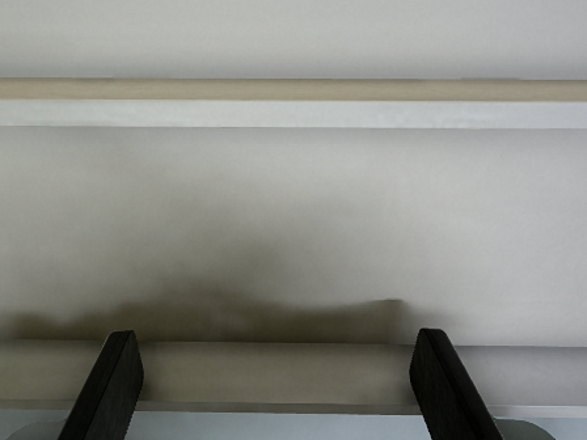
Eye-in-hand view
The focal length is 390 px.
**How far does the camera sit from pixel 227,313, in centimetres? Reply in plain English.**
12.6 cm from the camera.

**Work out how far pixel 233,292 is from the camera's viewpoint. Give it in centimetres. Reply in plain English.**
That's 12.2 cm.

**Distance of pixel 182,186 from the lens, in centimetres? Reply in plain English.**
10.4 cm or so.

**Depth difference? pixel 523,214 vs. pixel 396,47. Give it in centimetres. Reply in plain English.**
by 2.2 cm

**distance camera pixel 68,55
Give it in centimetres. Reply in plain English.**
Around 8.7 cm.

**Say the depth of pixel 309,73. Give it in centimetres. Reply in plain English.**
Close to 9.2 cm.

